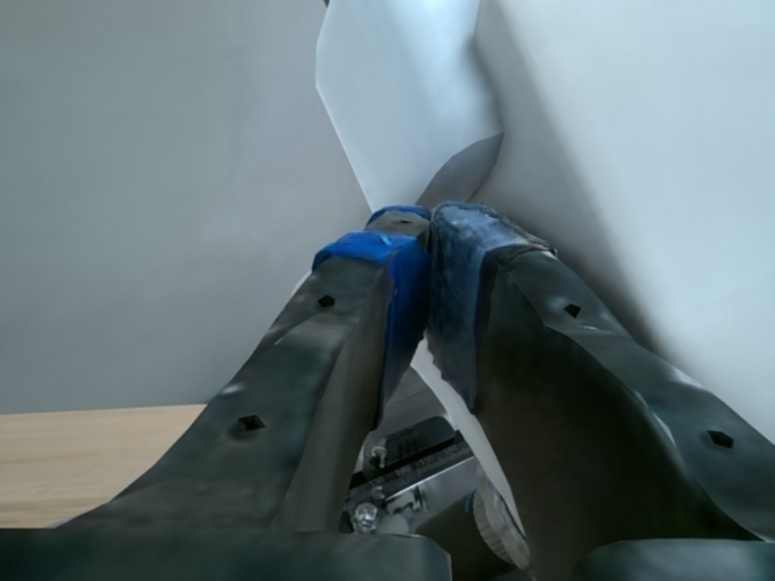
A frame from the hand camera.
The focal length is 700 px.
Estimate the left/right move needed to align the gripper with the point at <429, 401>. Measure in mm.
right by 11 mm

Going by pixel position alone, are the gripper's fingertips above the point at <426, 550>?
yes

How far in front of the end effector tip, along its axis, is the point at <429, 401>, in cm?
8.1 cm

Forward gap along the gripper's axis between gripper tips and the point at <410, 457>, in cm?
4.8 cm

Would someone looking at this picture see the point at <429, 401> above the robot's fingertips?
no

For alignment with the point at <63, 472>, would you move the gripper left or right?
left

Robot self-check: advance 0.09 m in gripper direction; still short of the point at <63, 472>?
yes

